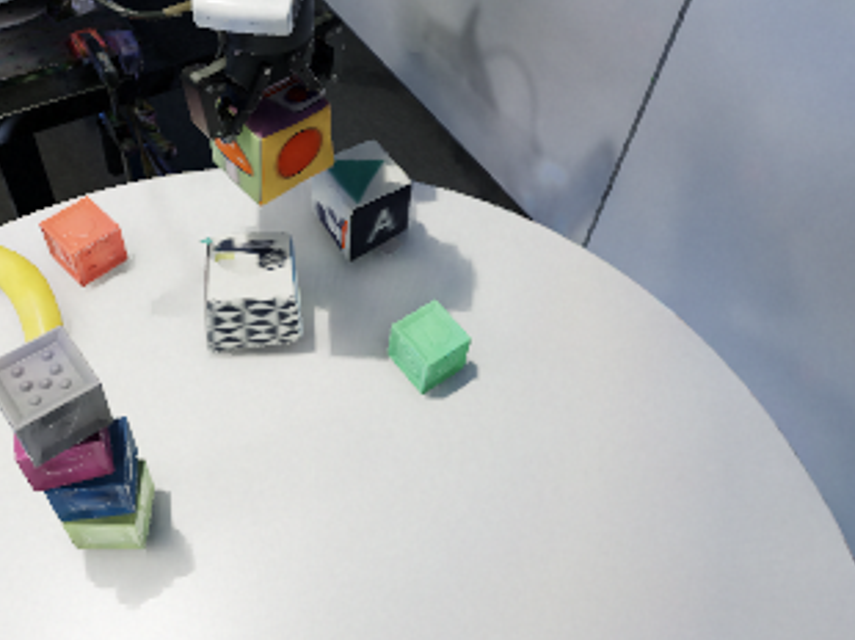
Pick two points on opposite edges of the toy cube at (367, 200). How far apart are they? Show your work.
Physical span ≈ 9.9 cm
Edge pixels: (328, 228), (405, 175)
Span in the image = √((405 - 328)² + (228 - 175)²) = 93 px
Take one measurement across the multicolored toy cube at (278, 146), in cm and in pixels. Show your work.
Physical span ≈ 11.0 cm
Edge pixels: (238, 187), (326, 99)
Span in the image = √((326 - 238)² + (187 - 99)²) = 124 px
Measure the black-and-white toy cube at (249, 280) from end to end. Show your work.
Physical span ≈ 10.6 cm
Edge pixels: (245, 231), (255, 344)
Span in the image = √((255 - 245)² + (344 - 231)²) = 113 px
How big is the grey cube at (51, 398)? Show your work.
Physical span ≈ 7.5 cm
Edge pixels: (20, 345), (78, 443)
Span in the image = √((78 - 20)² + (443 - 345)²) = 114 px
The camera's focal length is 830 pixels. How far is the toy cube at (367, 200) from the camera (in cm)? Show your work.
Distance = focal length × physical span / span in the image = 830 × 9.9 / 93 = 88.4 cm
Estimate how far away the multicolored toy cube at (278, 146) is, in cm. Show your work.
Distance = focal length × physical span / span in the image = 830 × 11.0 / 124 = 73.6 cm
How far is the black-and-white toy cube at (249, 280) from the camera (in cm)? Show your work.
Distance = focal length × physical span / span in the image = 830 × 10.6 / 113 = 77.9 cm
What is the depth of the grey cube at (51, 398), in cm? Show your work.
Distance = focal length × physical span / span in the image = 830 × 7.5 / 114 = 54.6 cm
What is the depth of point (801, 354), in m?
1.424
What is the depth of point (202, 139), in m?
1.983
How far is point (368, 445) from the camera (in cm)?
74.8
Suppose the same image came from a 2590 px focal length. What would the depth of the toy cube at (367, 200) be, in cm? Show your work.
Distance = focal length × physical span / span in the image = 2590 × 9.9 / 93 = 275.7 cm
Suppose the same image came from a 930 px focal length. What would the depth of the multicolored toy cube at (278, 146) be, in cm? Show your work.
Distance = focal length × physical span / span in the image = 930 × 11.0 / 124 = 82.5 cm
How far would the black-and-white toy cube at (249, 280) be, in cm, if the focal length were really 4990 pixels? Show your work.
Distance = focal length × physical span / span in the image = 4990 × 10.6 / 113 = 468.1 cm
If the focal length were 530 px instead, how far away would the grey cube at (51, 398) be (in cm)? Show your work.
Distance = focal length × physical span / span in the image = 530 × 7.5 / 114 = 34.9 cm
